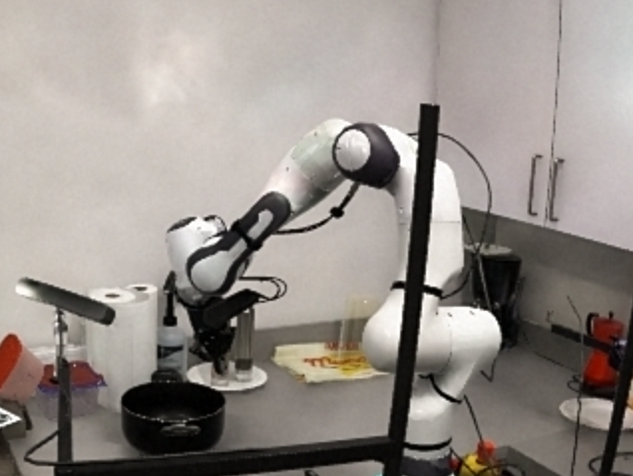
range to the spot at [241, 54]:
2.19 m
lens-to-spot at [554, 327] distance:
1.90 m
viewer distance to the black pot at [180, 407]:
1.88 m
farther target (the spot at [2, 136], the spot at [506, 291]):
the spot at [506, 291]
camera depth of the spot at [104, 30]:
1.97 m
